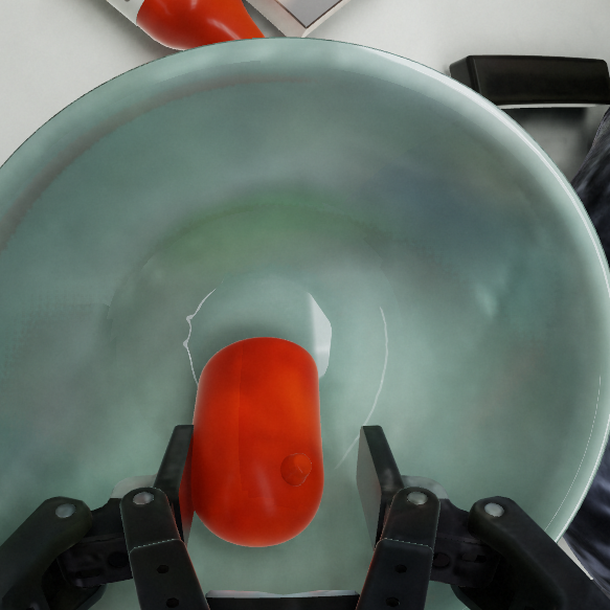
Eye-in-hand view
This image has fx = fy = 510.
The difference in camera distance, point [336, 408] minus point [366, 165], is 2.3in.
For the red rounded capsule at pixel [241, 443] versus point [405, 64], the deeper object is the red rounded capsule at pixel [241, 443].
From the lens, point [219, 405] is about 5.7in away.
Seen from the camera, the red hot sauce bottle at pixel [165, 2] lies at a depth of 5.0in.
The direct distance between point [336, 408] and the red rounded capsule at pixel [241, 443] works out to 2.5in.
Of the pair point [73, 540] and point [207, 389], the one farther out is point [207, 389].
